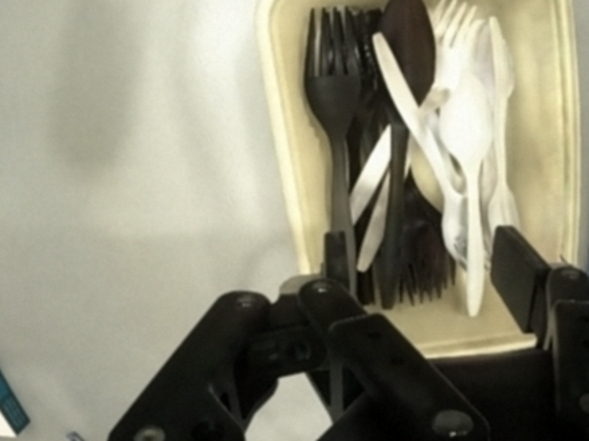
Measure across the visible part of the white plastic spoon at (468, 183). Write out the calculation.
Physical size ~ 14.0 cm
Edge pixels: (462, 69), (475, 314)
Size in pixels = sqrt((475 - 462)**2 + (314 - 69)**2) = 245 px
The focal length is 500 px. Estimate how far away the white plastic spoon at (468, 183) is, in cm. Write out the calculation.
Depth = focal length * physical size / size in pixels = 500 * 14.0 / 245 = 28.6 cm
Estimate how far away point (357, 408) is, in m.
0.085
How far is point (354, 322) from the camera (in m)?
0.099
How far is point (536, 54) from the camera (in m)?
0.238
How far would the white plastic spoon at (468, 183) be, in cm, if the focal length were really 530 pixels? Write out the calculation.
Depth = focal length * physical size / size in pixels = 530 * 14.0 / 245 = 30.3 cm
